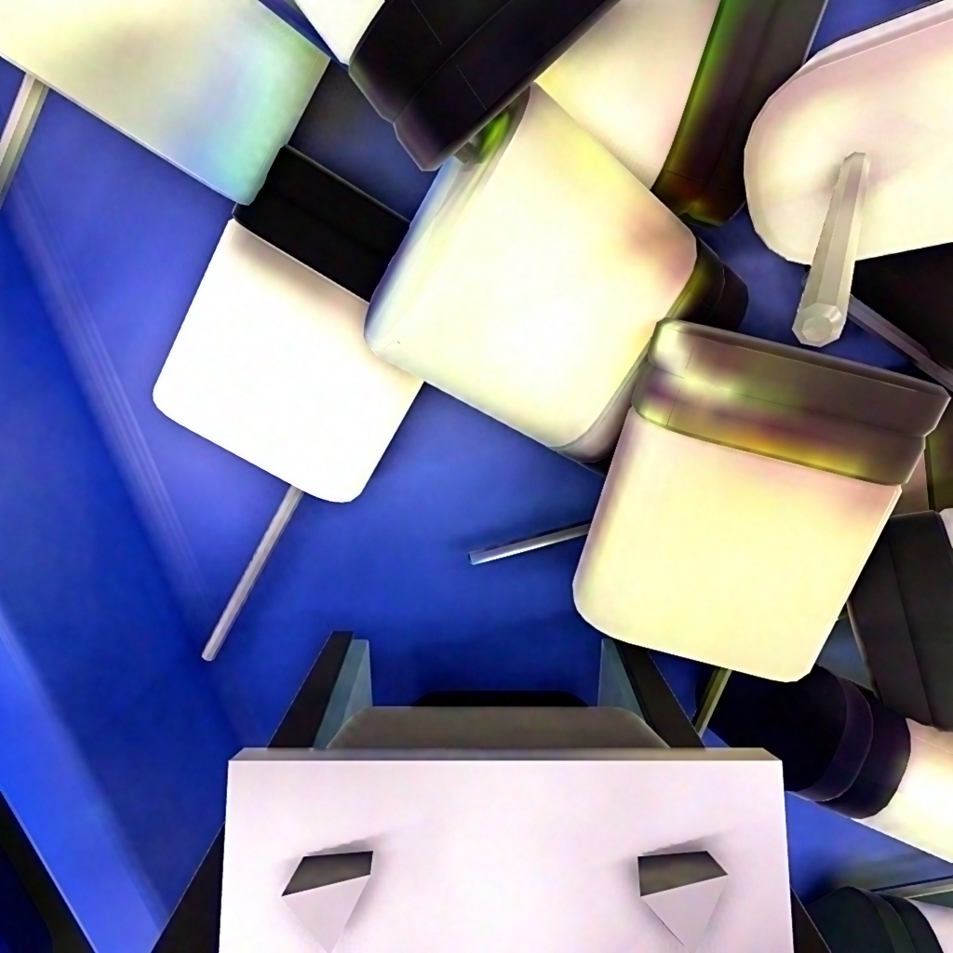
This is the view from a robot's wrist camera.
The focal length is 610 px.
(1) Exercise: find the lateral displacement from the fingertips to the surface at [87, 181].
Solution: Left by 69 mm.
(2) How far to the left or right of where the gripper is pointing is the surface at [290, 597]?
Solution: Left by 41 mm.
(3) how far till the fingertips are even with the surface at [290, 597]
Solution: 13 mm.
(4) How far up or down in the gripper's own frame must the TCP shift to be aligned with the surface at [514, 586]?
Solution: Up by 18 mm.
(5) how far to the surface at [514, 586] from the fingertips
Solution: 23 mm.
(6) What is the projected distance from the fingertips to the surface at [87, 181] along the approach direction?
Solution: 14 mm.
